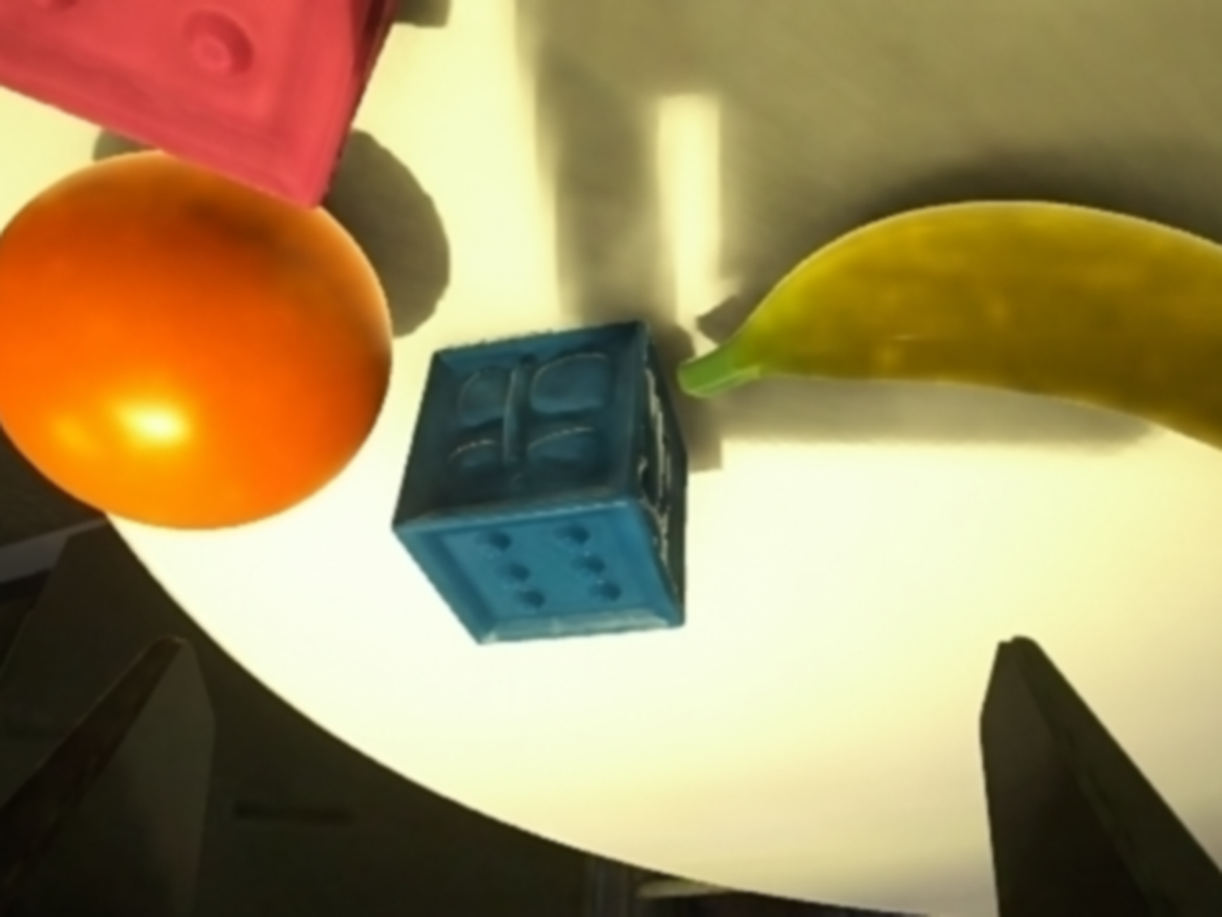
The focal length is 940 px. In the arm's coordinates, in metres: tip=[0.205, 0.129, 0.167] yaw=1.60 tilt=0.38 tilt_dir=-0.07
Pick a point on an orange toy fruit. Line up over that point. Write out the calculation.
Orange toy fruit: pixel (176, 390)
Where the gripper would land: (643, 20)
Error right in the picture: about -0.074 m
Error up in the picture: about -0.031 m
Picture right, in the arm's axes = (cos(yaw), sin(yaw)) = (cos(1.60), sin(1.60)) = (-0.029, 1.000)
Picture up, in the arm's axes = (-sin(yaw), cos(yaw)) = (-1.000, -0.029)
Move = error right * picture right + error up * picture up = -0.074 * (-0.029, 1.000) + (-0.031) * (-1.000, -0.029) = (0.033, -0.073) m
Goal = tip + move = (0.205, 0.129) + (0.033, -0.073) = (0.238, 0.056) m
Distance to move = sqrt(0.033^2 + (-0.073)^2) = 0.080 m
Lined up already (within 0.02 m)? 0.080 >= 0.02, so no
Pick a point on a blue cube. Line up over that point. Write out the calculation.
Blue cube: pixel (563, 429)
Where the gripper would land: (643, 20)
Error right in the picture: about -0.016 m
Error up in the picture: about -0.078 m
Picture right, in the arm's axes = (cos(yaw), sin(yaw)) = (cos(1.60), sin(1.60)) = (-0.029, 1.000)
Picture up, in the arm's axes = (-sin(yaw), cos(yaw)) = (-1.000, -0.029)
Move = error right * picture right + error up * picture up = -0.016 * (-0.029, 1.000) + (-0.078) * (-1.000, -0.029) = (0.078, -0.014) m
Goal = tip + move = (0.205, 0.129) + (0.078, -0.014) = (0.283, 0.115) m
Distance to move = sqrt(0.078^2 + (-0.014)^2) = 0.079 m
Lined up already (within 0.02 m)? 0.079 >= 0.02, so no
